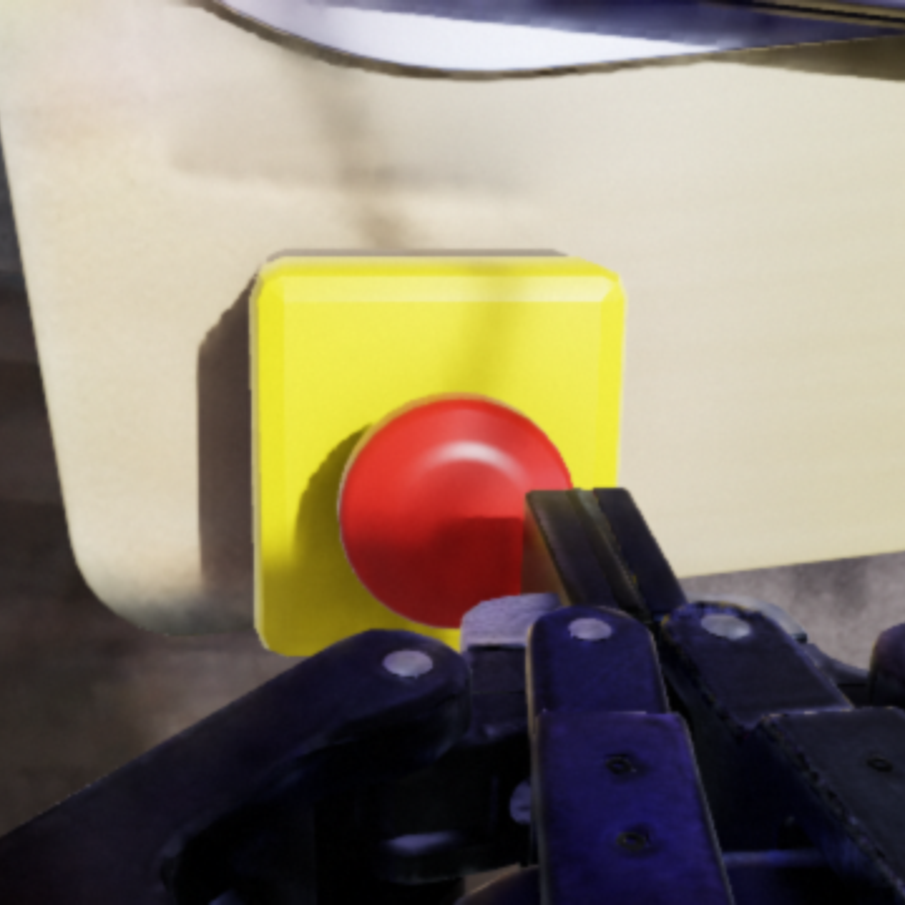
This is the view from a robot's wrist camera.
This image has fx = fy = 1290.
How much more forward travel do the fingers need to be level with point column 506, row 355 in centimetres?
6.4 centimeters
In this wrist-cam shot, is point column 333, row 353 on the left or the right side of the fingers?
left
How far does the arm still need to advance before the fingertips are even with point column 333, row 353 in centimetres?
6.4 centimeters
